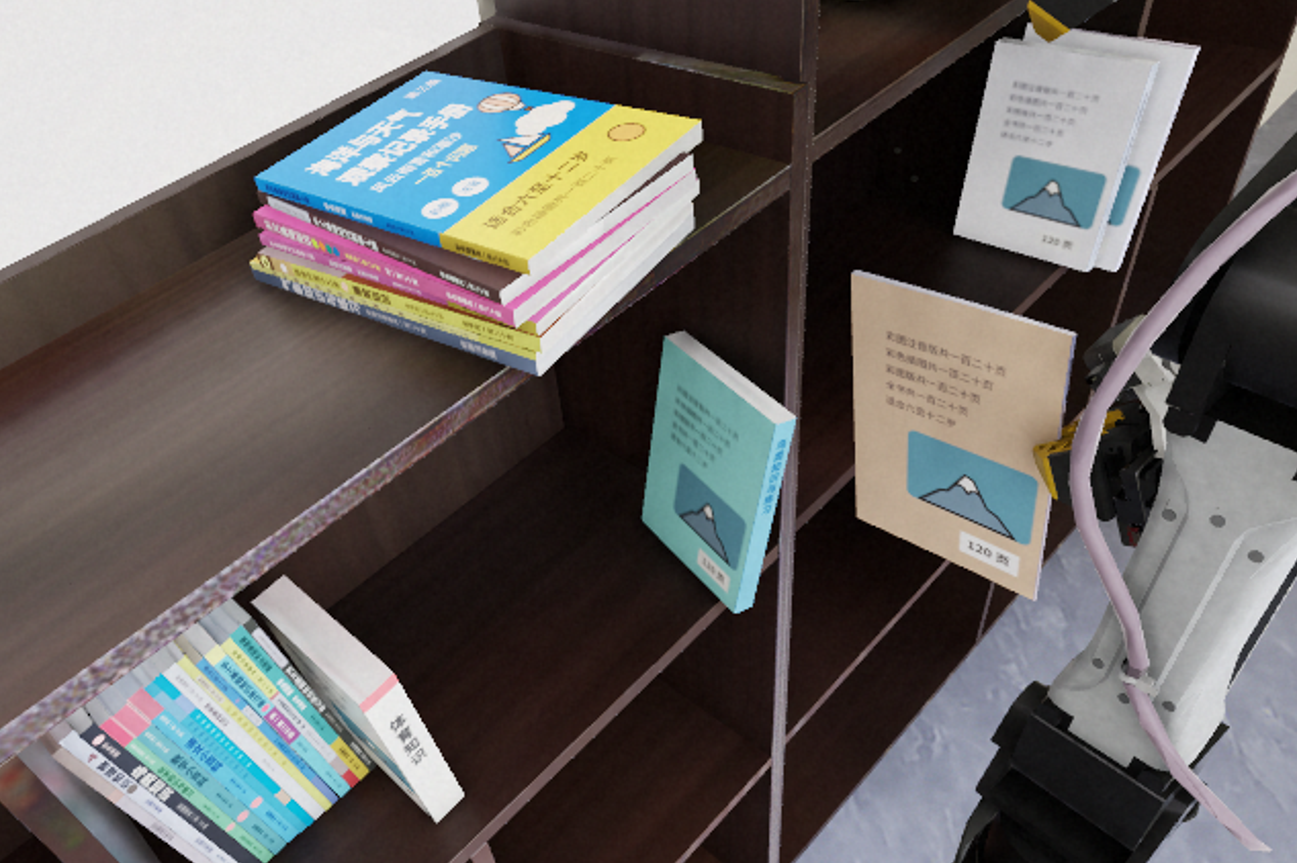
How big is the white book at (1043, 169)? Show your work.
Physical size ≈ 22.8 cm
Edges: (1019, 253), (1078, 49)
Size in the image = √((1078 - 1019)² + (253 - 49)²) = 212 px
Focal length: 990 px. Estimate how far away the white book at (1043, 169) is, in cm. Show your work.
Distance from the camera = focal length · physical size / size in the image = 990 · 22.8 / 212 = 106.5 cm
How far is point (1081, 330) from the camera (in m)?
1.46
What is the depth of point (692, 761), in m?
1.20
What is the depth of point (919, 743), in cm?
168.3
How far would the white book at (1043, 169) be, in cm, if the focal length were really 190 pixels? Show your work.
Distance from the camera = focal length · physical size / size in the image = 190 · 22.8 / 212 = 20.4 cm
